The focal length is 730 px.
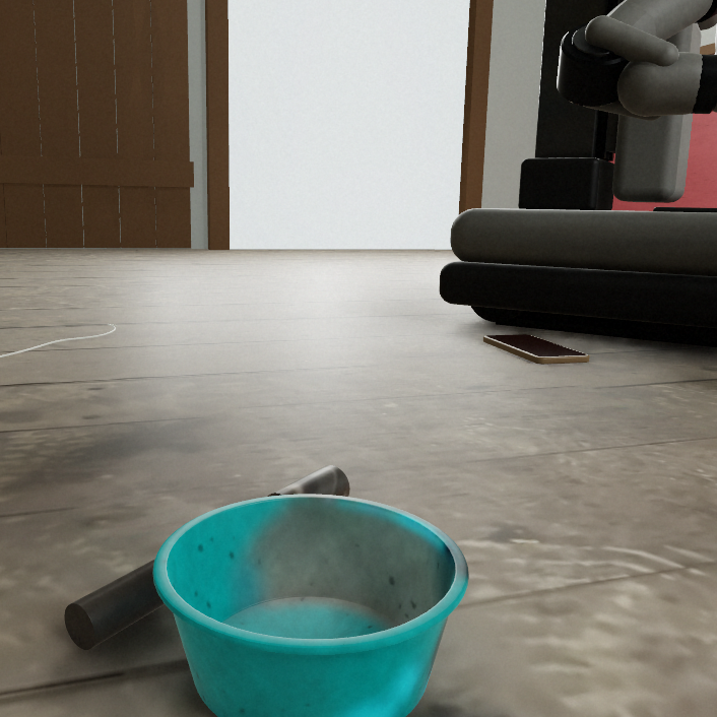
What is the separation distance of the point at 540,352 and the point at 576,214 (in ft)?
0.836

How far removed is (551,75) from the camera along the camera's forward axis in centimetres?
122.3

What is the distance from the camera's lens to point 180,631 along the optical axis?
0.278 metres

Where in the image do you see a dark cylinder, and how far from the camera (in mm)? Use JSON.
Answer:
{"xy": [114, 609], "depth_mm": 316}

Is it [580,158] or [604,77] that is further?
[580,158]

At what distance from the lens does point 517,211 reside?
112.6 cm

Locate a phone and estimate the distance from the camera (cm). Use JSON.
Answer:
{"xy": [531, 351], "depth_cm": 95.7}

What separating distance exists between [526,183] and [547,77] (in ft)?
0.581

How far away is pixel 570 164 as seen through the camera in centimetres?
120.5

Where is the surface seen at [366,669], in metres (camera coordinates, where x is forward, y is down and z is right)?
(0.253, 0.107, 0.002)

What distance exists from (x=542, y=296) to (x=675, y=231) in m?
0.198

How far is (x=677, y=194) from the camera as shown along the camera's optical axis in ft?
3.951

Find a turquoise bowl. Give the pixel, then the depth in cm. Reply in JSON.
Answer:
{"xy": [304, 659], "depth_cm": 24.6}

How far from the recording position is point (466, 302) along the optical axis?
116.6 cm

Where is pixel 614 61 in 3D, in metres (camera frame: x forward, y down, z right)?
(0.846, -0.343, 0.295)

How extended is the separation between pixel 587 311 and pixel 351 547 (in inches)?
31.88

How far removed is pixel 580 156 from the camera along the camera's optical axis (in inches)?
48.16

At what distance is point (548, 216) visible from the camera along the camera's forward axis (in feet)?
3.591

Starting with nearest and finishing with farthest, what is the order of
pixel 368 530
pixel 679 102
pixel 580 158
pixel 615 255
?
pixel 368 530
pixel 679 102
pixel 615 255
pixel 580 158

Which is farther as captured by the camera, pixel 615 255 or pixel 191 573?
pixel 615 255
